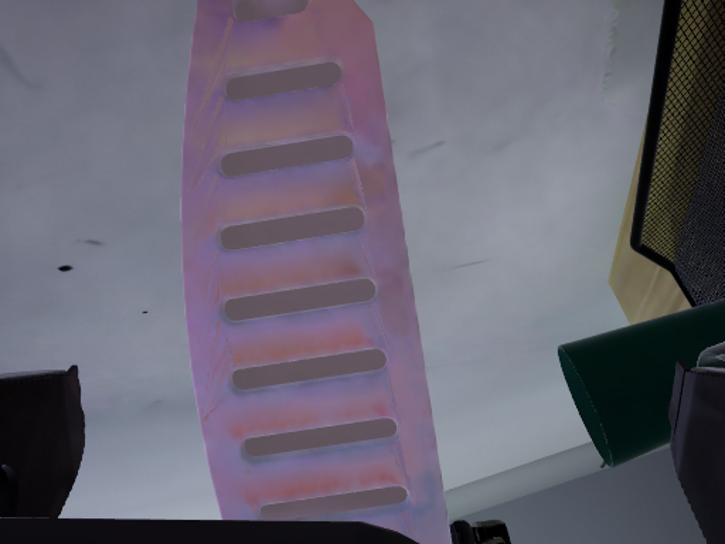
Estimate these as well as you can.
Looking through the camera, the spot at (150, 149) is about 13.6 inches away.
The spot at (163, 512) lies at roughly 44.7 inches from the camera.
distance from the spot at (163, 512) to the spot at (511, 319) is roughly 28.5 inches
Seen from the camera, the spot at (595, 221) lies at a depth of 23.0 inches.
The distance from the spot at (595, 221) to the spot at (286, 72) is 18.8 inches.
